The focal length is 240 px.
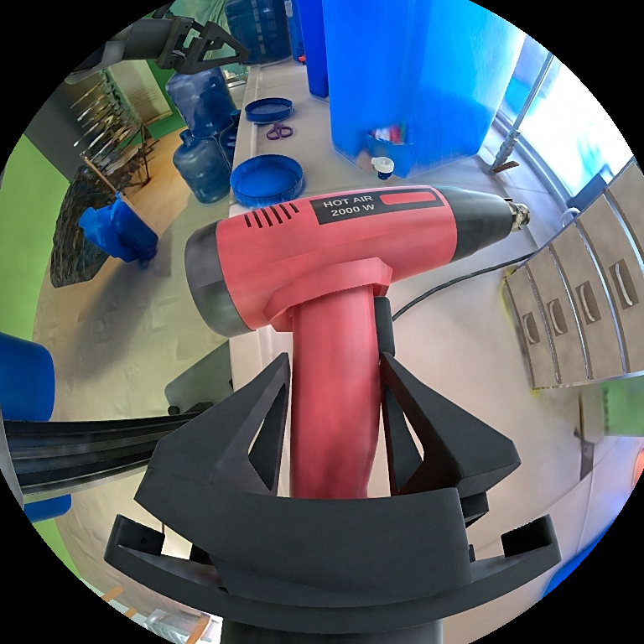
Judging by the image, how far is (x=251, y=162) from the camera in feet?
1.15

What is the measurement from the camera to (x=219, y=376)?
76.2 cm

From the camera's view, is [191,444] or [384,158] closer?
[191,444]

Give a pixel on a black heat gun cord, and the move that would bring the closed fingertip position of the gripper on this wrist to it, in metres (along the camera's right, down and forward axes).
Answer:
(448, 283), offset (0.160, -0.070, 0.172)

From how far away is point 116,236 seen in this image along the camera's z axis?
89.7cm

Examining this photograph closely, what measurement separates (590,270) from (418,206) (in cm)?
21.6

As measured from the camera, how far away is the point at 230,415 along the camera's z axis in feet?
0.20

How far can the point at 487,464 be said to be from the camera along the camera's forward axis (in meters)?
0.04

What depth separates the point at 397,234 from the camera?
0.12 metres

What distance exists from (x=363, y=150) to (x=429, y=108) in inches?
5.01

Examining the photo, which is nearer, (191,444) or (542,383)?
(191,444)

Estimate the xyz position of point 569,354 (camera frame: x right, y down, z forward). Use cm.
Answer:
(28.4, 3.7, 17.4)

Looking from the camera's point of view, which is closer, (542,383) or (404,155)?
(542,383)

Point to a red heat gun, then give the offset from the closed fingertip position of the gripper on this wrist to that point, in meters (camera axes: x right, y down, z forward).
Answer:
(334, 321), offset (-0.001, -0.020, -0.006)

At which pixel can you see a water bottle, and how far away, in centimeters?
(206, 91), 60.8 centimeters

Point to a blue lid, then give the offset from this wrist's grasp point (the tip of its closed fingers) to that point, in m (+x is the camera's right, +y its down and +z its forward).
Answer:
[265, 188], offset (-0.099, -0.238, 0.232)

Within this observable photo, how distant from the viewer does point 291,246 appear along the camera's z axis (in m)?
0.11

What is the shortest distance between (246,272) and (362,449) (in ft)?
0.31

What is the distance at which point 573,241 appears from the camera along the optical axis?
14.6 cm

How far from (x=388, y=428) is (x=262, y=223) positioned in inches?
4.43

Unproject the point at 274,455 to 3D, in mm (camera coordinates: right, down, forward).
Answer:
(-20, 55, 89)
